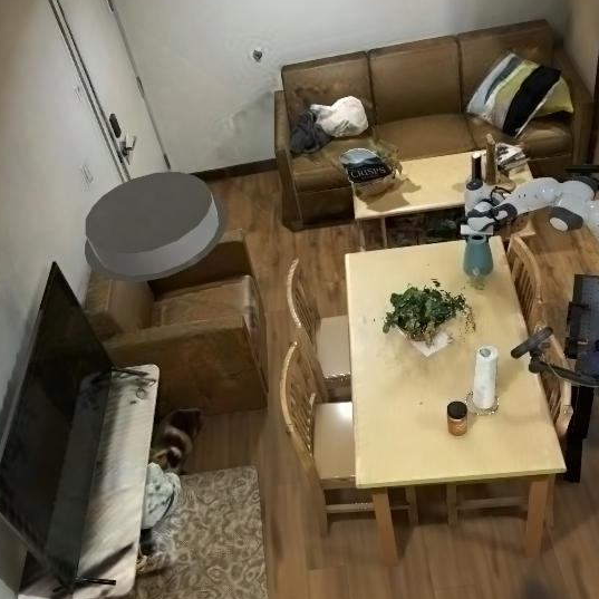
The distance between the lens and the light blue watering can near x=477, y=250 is 3.27 m.
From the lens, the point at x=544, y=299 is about 4.27 m away.
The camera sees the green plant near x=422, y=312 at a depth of 3.12 m.
